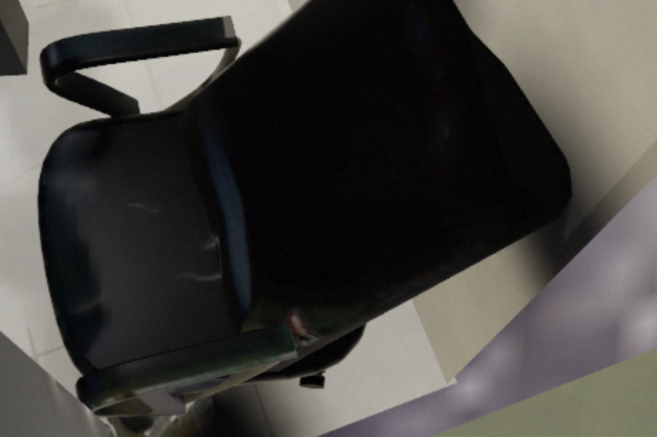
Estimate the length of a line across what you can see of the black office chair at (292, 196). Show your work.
True size ≈ 61.2 cm
Edges: (227, 15), (349, 353)
Apparent size = √((349 − 227)² + (353 − 15)²) = 359 px
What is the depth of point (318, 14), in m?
1.634
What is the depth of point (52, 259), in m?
1.838
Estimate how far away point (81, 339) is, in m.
1.781
